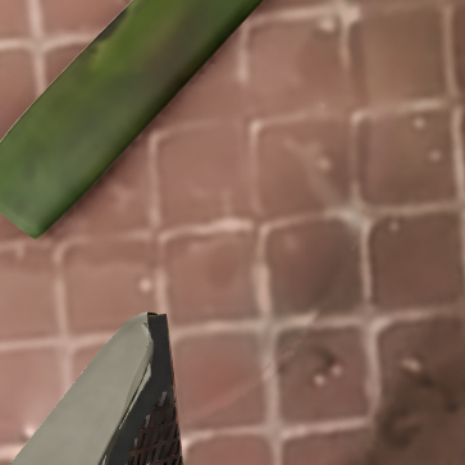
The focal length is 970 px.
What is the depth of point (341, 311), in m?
0.217
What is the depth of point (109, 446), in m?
0.104
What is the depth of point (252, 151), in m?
0.219
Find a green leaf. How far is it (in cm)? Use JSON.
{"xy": [131, 81], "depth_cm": 21.4}
